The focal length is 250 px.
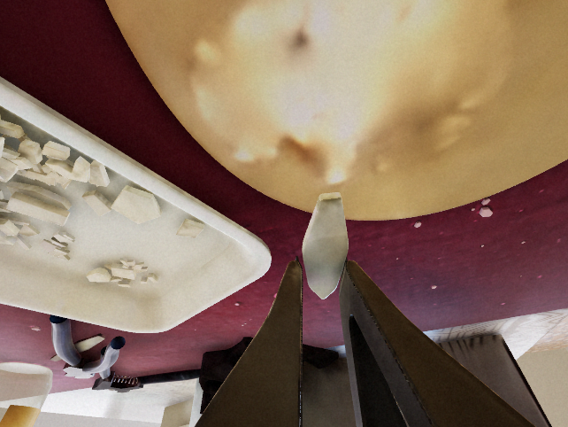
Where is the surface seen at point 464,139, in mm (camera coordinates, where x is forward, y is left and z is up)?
(107, -77, 31)

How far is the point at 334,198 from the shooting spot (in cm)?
7.5

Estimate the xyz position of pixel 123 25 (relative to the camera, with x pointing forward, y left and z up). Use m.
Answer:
(0.076, 0.047, 0.055)

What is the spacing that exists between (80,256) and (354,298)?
167mm

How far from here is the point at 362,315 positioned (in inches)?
2.69

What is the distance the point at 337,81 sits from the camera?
0.089 metres

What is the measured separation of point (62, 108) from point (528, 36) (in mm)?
164

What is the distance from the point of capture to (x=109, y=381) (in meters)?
0.326

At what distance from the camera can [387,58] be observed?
0.085 m

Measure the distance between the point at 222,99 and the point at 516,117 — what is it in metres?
0.116

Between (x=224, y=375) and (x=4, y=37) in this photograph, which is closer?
(x=4, y=37)

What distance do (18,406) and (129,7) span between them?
16.51 inches

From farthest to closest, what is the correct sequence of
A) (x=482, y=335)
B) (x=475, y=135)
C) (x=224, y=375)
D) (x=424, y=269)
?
(x=482, y=335)
(x=224, y=375)
(x=424, y=269)
(x=475, y=135)

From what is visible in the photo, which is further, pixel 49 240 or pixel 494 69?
pixel 49 240

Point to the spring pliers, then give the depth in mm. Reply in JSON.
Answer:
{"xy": [118, 384], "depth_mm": 360}

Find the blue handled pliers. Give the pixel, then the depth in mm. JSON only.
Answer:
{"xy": [83, 370], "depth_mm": 276}

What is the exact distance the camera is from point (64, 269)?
0.163m

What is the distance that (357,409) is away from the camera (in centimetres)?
7.3

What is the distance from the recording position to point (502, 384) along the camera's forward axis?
0.912ft
